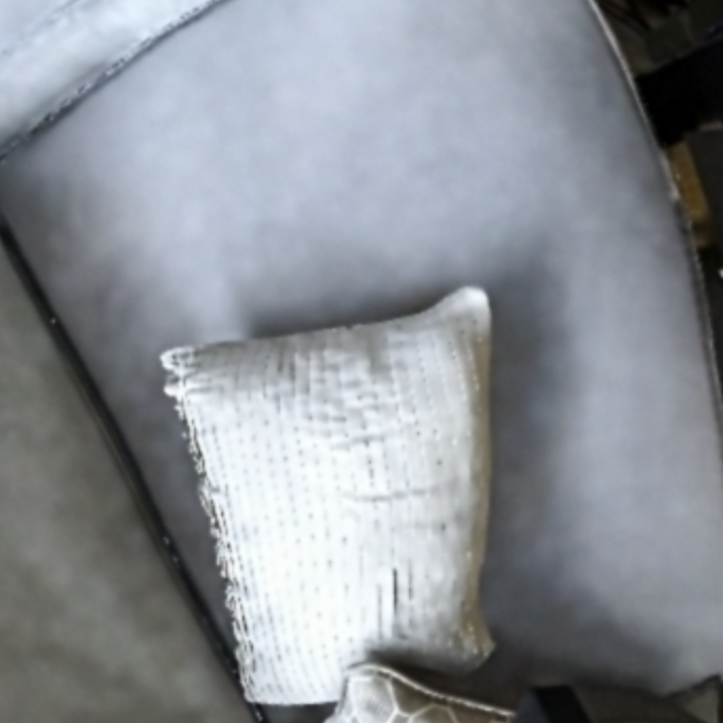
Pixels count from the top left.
So how far away from us is the cream ribbed pillow at (357, 483) in this picture in inches? Number only. Answer: 18.5
How much distance separates the camera from pixel (650, 264) in inches? Number only. Answer: 21.2
Camera-to-pixel (477, 494) range in inches? Number only. Answer: 19.7
Camera distance of pixel (565, 95) in inches? Number only. Answer: 19.5
Need depth of pixel (323, 378) from the camera. Report lengths in inches. Number only. Answer: 18.9
How far is pixel (144, 713) from me, looking through this camera in inches? Number only. Answer: 22.2
